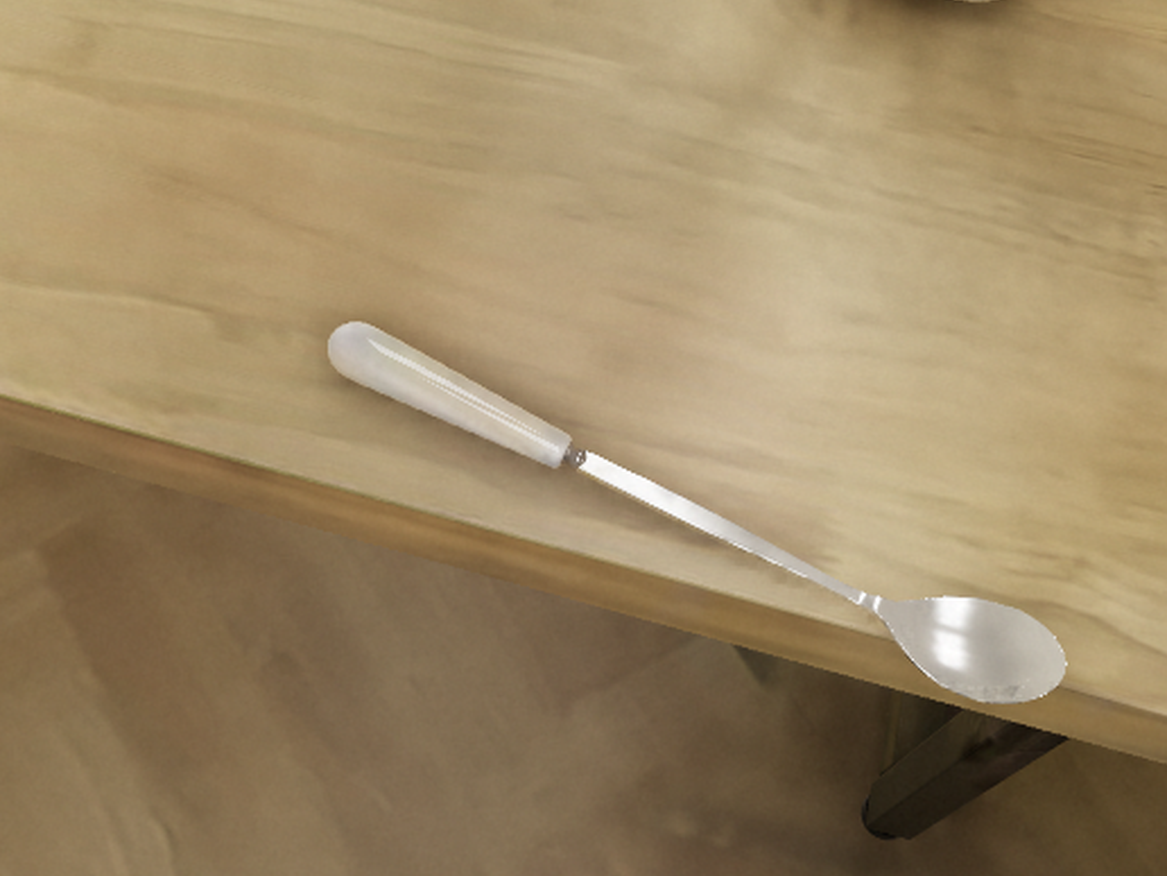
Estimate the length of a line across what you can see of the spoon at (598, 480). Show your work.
Real size ≈ 17.3 cm
Edges: (332, 364), (1058, 682)
Size in pixels = √((1058 - 332)² + (682 - 364)²) = 793 px
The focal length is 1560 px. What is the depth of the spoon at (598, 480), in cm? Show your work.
Distance = focal length × real size / size in pixels = 1560 × 17.3 / 793 = 34.0 cm
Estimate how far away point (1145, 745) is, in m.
0.36
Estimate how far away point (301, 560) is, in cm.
106.7
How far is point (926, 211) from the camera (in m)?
0.40
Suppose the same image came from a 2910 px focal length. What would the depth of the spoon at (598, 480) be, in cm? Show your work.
Distance = focal length × real size / size in pixels = 2910 × 17.3 / 793 = 63.5 cm
